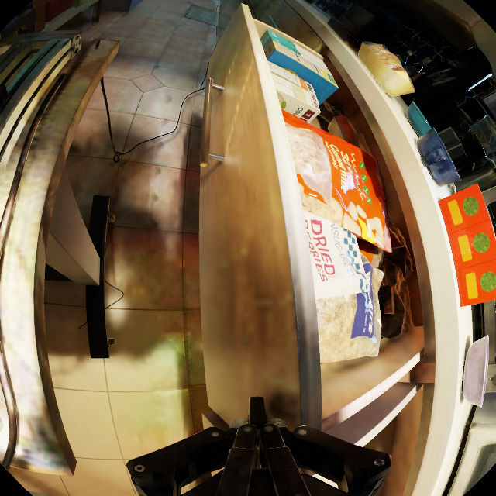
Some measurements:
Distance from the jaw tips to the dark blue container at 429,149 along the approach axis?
0.094 m
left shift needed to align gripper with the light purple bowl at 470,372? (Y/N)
N
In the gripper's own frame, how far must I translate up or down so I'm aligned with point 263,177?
up 0.180 m
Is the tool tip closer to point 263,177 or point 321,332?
point 321,332
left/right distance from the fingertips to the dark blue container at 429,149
right 0.298 m
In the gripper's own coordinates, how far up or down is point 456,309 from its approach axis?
up 0.045 m
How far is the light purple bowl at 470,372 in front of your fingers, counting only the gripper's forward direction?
0.033 m
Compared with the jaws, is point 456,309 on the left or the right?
right
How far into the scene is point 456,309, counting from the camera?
0.201 m
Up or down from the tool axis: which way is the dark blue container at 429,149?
up
